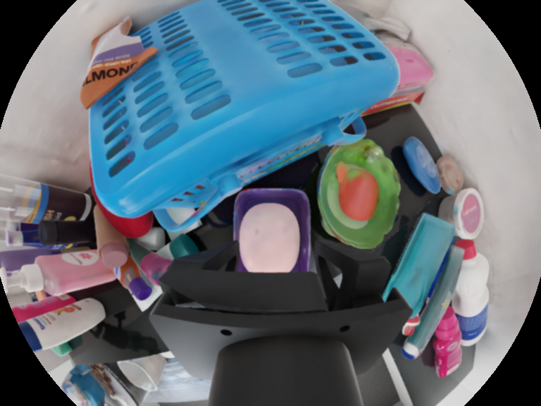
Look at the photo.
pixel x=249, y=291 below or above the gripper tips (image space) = below
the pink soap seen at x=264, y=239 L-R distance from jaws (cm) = 1.1 left
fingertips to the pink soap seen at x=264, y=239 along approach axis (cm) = 3.1
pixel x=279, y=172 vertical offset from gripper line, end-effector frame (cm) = 4.6 up
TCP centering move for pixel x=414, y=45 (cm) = 22.2 right, 26.7 up
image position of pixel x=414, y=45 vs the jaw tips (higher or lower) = higher
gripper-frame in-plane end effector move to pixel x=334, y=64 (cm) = 4.5 right, 15.0 up
